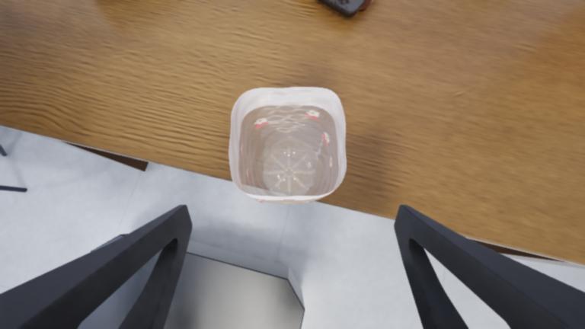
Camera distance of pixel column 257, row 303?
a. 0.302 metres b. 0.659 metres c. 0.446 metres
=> b. 0.659 metres
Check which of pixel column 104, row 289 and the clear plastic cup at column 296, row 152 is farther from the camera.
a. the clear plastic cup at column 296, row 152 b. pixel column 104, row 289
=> a. the clear plastic cup at column 296, row 152
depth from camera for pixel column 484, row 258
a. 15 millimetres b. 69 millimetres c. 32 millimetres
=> b. 69 millimetres
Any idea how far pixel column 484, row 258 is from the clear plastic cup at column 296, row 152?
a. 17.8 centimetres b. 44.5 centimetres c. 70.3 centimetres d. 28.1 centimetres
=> a. 17.8 centimetres
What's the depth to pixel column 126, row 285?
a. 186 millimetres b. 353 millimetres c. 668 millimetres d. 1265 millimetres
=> c. 668 millimetres
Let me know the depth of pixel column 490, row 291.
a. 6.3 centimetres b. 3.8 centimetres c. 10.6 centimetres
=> a. 6.3 centimetres
